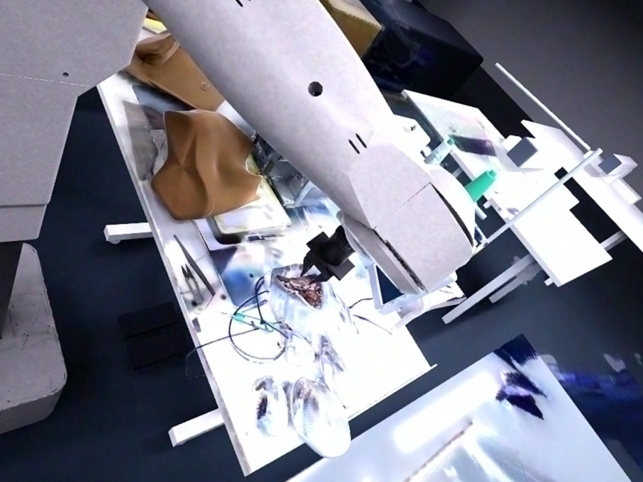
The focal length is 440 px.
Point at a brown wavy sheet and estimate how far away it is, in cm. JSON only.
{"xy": [207, 186], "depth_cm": 97.1}
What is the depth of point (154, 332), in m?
1.669
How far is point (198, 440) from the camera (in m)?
1.507
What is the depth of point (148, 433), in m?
1.439
